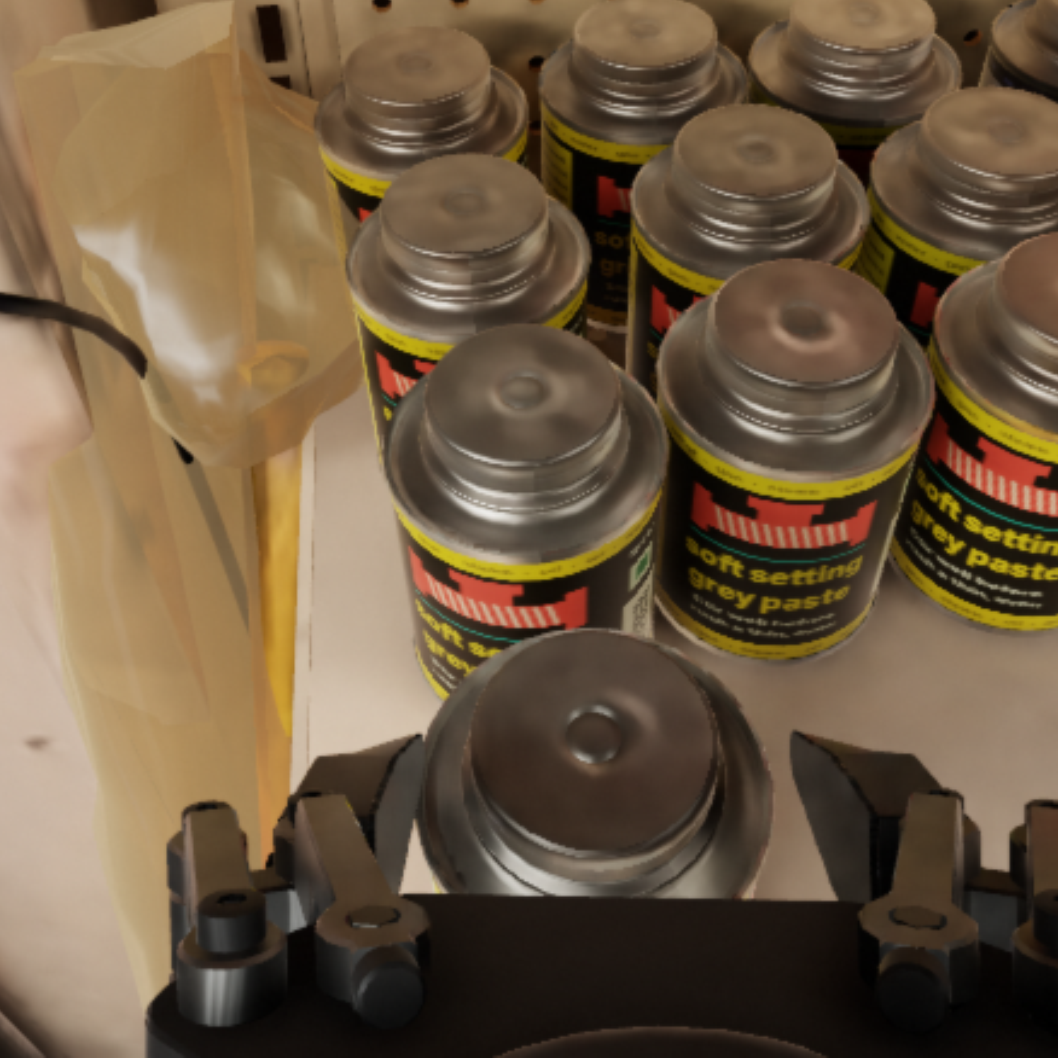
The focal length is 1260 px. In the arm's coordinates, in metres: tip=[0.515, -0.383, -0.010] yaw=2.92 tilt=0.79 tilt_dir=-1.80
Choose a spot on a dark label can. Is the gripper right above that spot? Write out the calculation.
Dark label can: pixel (851, 387)
Spot straight below the gripper: (599, 926)
Offset right in the picture: about 0.057 m
Offset up in the picture: about 0.082 m
Picture right, in the arm's axes = (cos(yaw), sin(yaw)) = (cos(2.92), sin(2.92)) = (-0.976, 0.220)
Picture up, in the arm's axes = (-sin(yaw), cos(yaw)) = (-0.220, -0.976)
Move = offset right * picture right + offset up * picture up = 0.057 * (-0.976, 0.220) + 0.082 * (-0.220, -0.976) = (-0.074, -0.067) m
New position = tip + move = (0.515, -0.383) + (-0.074, -0.067) = (0.441, -0.450) m
Length of the move = sqrt((-0.074)^2 + (-0.067)^2) = 0.100 m
Lined up (within 0.02 m)? 0.100 >= 0.02, so no
